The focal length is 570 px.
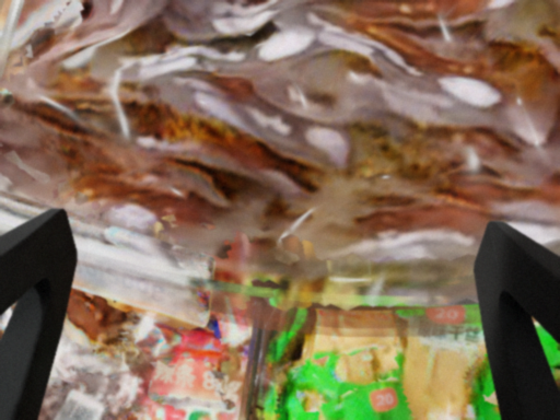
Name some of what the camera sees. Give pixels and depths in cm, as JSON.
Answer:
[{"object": "loose packet", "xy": [187, 376], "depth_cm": 34.0}]

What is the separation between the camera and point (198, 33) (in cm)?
17.6

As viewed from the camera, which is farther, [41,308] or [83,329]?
[83,329]

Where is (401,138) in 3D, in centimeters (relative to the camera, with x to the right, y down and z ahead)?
(3.7, -2.2, 17.1)

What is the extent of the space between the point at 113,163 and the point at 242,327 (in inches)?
7.74

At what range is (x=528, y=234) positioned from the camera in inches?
6.10

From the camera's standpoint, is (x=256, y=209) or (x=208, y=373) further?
(x=208, y=373)

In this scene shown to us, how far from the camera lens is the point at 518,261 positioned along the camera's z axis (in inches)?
4.00

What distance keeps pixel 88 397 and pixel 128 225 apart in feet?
0.702

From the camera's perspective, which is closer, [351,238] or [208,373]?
[351,238]

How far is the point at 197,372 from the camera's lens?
336 millimetres

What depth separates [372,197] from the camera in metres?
0.182

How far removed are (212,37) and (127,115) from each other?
3.6 cm

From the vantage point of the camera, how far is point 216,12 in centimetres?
17.7

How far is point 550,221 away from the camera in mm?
153

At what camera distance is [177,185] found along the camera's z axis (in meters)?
0.173

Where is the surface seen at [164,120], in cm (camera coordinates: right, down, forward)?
(-3.4, -2.7, 17.0)
